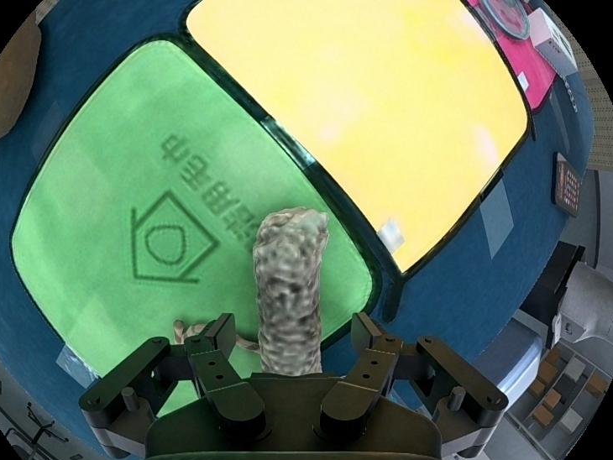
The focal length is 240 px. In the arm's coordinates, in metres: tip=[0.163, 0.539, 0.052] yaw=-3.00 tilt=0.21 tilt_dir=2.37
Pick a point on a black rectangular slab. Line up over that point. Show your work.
Black rectangular slab: at (557, 194)
Where the gripper would land: (288, 305)
Error right in the image ≈ 0.398 m
Error up in the image ≈ 0.108 m
Image right, in the arm's axes = (cos(yaw), sin(yaw)) = (cos(-3.00), sin(-3.00)) = (-0.990, -0.141)
Image up, in the arm's axes = (-sin(yaw), cos(yaw)) = (0.141, -0.990)
Move = error right × image right + error up × image up = 0.398 × (-0.990, -0.141) + 0.108 × (0.141, -0.990) = (-0.379, -0.163) m
New position = tip + move = (0.163, 0.539) + (-0.379, -0.163) = (-0.216, 0.376) m
Distance to move = √((-0.379)² + (-0.163)²) = 0.413 m
Lined up to begin with (within 0.02 m)? 0.413 ≥ 0.02, so no
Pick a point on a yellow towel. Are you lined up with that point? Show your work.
Yellow towel: at (394, 86)
Where the gripper would land: (288, 305)
Error right in the image ≈ 0.083 m
Error up in the image ≈ 0.168 m
Image right, in the arm's axes = (cos(yaw), sin(yaw)) = (cos(-3.00), sin(-3.00)) = (-0.990, -0.141)
Image up, in the arm's axes = (-sin(yaw), cos(yaw)) = (0.141, -0.990)
Move = error right × image right + error up × image up = 0.083 × (-0.990, -0.141) + 0.168 × (0.141, -0.990) = (-0.058, -0.178) m
New position = tip + move = (0.163, 0.539) + (-0.058, -0.178) = (0.105, 0.361) m
Distance to move = √((-0.058)² + (-0.178)²) = 0.187 m
Lined up (within 0.02 m)? 0.187 ≥ 0.02, so no
